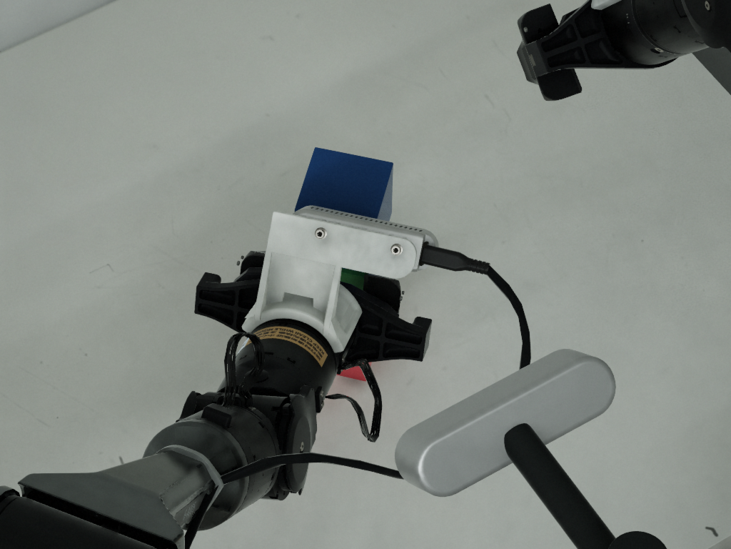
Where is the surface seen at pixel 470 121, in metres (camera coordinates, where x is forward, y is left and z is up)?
(1.643, -0.075, 0.109)

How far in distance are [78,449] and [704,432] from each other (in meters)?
0.406

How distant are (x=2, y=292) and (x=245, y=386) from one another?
364 mm

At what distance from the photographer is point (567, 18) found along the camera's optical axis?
1345 millimetres

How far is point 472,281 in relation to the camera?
1.563 m

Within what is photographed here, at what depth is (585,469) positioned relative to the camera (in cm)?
148.0

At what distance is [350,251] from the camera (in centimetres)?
132.4

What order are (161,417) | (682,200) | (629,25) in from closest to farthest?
1. (629,25)
2. (161,417)
3. (682,200)

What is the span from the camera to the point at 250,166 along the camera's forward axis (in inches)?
63.69

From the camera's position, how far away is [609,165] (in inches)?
63.82

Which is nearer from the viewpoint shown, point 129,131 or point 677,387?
point 677,387

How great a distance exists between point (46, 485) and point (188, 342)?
1.583 ft

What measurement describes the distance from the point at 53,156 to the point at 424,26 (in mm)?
291

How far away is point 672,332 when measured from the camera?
1541 millimetres

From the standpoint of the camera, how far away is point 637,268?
1571 millimetres

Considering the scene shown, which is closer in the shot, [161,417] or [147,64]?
[161,417]

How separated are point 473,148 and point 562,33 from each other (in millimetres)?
292

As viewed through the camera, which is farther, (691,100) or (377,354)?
(691,100)

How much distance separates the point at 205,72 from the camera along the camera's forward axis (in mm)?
1667

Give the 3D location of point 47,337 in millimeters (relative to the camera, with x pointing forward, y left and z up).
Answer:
(1534, 212, -42)

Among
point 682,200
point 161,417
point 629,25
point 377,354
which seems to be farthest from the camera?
point 682,200

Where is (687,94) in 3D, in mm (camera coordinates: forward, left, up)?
(1659, -232, 130)

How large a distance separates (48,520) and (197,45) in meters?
0.715
